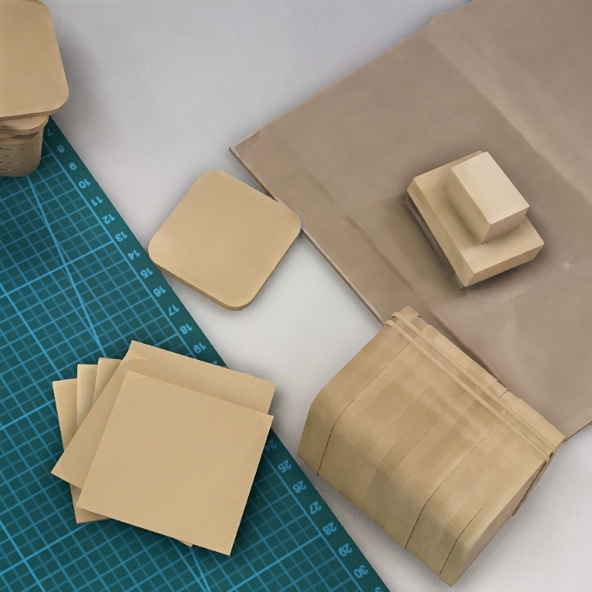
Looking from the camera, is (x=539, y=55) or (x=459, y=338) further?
(x=539, y=55)

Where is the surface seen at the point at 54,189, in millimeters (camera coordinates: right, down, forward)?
(-102, -45, 653)

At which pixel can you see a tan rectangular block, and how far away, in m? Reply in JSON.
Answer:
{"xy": [488, 219], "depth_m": 0.633}

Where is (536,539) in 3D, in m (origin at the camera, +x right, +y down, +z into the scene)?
(0.095, 0.097, 0.610)

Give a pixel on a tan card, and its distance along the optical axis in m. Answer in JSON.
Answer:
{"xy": [65, 469], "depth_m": 0.578}

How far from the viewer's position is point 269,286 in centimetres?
64.9

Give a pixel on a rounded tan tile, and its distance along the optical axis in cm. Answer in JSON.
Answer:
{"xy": [210, 248], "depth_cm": 64.8}

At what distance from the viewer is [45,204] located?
2.128ft

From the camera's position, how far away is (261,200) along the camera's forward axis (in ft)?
2.177

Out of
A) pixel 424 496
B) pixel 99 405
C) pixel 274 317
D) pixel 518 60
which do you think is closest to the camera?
pixel 424 496

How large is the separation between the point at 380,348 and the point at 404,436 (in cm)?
3.6

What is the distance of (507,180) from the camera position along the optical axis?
0.645 m

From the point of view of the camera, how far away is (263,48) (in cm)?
70.9

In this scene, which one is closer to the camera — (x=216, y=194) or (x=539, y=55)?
(x=216, y=194)

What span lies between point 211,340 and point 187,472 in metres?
0.070

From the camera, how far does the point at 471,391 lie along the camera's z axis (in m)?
0.573

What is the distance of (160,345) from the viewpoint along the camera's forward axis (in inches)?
24.58

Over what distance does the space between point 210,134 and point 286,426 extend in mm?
144

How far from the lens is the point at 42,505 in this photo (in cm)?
58.4

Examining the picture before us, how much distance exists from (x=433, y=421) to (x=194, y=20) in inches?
9.70
